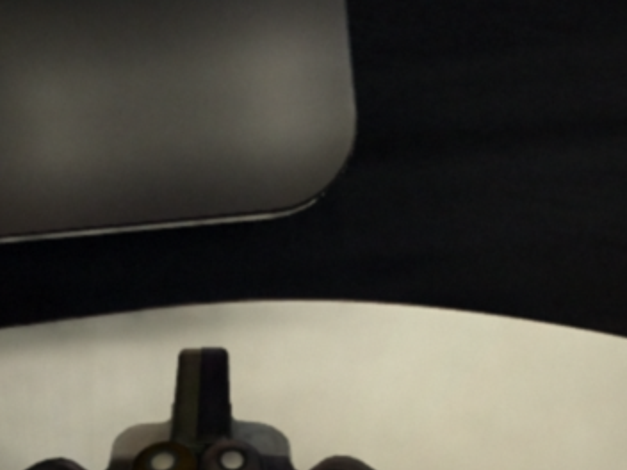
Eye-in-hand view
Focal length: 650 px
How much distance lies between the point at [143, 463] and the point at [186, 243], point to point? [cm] 94.5 centimetres
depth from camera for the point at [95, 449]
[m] 0.292 metres
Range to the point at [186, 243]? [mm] 1041 millimetres
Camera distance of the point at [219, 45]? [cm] 15.9 centimetres
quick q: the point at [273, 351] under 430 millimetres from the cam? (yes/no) yes
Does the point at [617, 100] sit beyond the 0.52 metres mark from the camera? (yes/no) yes
